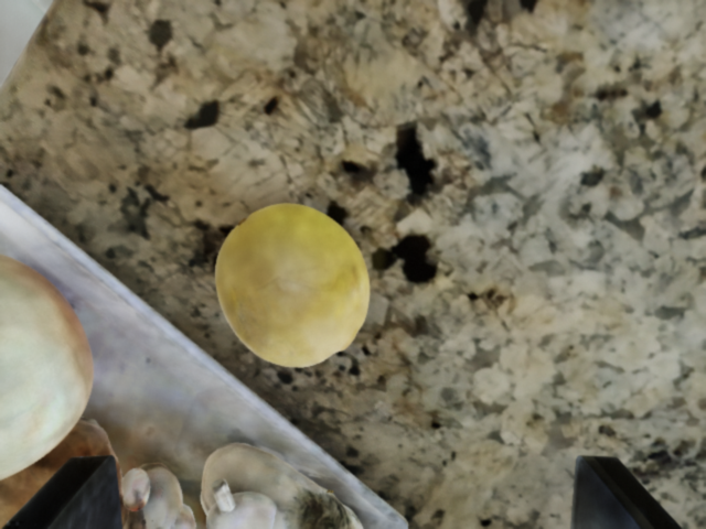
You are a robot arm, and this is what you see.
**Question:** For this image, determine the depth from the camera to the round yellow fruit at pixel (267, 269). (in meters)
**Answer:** 0.166 meters

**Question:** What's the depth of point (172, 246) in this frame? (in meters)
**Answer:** 0.226 meters

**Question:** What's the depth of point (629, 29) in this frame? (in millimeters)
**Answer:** 174 millimeters

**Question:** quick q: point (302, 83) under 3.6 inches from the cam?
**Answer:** no

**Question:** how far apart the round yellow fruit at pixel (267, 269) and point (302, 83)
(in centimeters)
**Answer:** 8.1 centimeters

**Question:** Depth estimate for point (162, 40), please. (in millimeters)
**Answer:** 199 millimeters

